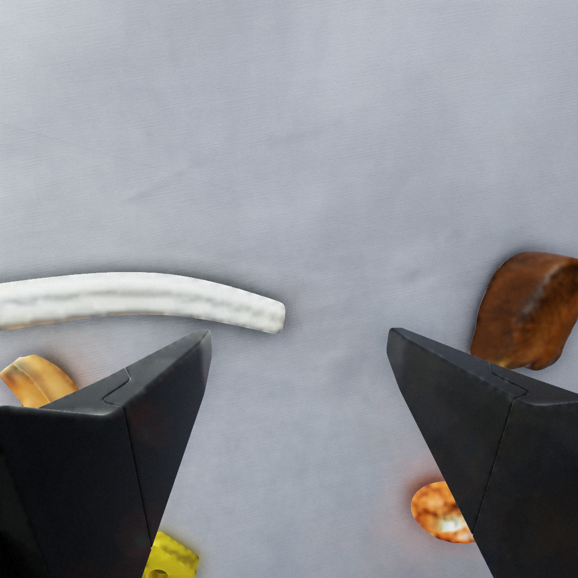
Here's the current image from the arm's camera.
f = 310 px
Let me know the depth of point (177, 26).
=> Roughly 135 millimeters.
How much distance separates the camera from point (520, 239)?
=> It's about 156 millimeters away.
Quick check: how far is point (524, 297) from point (119, 111)?
=> Straight line: 200 millimeters.
i need the depth for point (119, 111)
=> Around 138 millimeters.
Is point (524, 297) less than 200 millimeters away from where the picture was taken? True or false?
=> true
Need depth of point (89, 163) from the camera.
=> It's 140 millimeters away.
